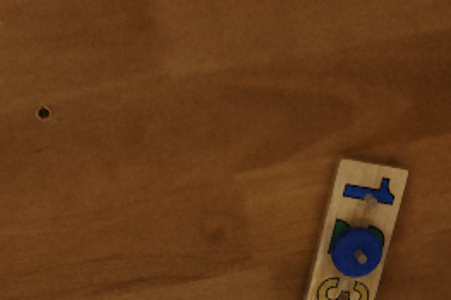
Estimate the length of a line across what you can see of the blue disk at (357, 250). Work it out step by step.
True size ~ 3.9 cm
Edges: (338, 270), (375, 233)
Size in pixels = sqrt((375 - 338)**2 + (270 - 233)**2) = 52 px
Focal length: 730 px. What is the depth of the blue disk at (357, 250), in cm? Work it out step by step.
Depth = focal length * true size / size in pixels = 730 * 3.9 / 52 = 54.8 cm
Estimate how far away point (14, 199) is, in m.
0.514
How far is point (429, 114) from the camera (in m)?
0.539
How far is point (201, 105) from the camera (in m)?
0.514
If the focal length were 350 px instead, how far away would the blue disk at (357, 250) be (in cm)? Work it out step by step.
Depth = focal length * true size / size in pixels = 350 * 3.9 / 52 = 26.2 cm
